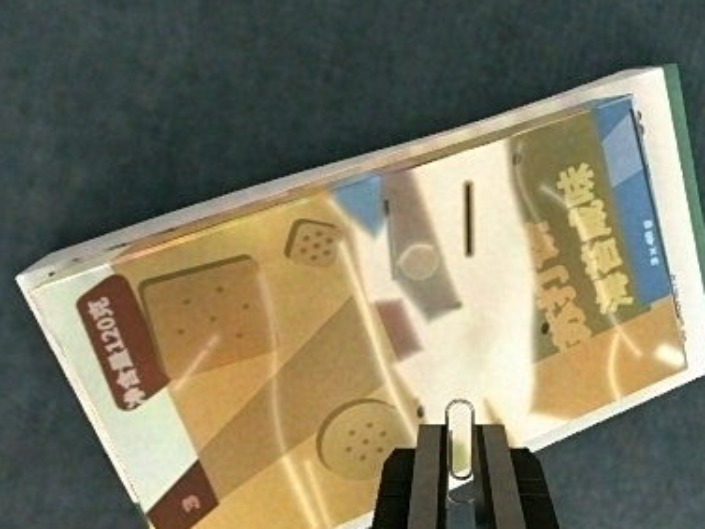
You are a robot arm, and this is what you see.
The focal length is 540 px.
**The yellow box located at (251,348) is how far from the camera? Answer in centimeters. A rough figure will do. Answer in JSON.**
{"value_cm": 14}

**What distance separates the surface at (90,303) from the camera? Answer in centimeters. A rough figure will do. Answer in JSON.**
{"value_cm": 14}

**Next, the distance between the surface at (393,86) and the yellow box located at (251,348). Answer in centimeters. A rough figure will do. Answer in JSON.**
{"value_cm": 9}

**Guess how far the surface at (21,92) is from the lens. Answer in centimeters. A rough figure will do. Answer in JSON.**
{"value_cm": 16}

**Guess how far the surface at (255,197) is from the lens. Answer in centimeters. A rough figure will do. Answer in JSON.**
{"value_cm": 16}

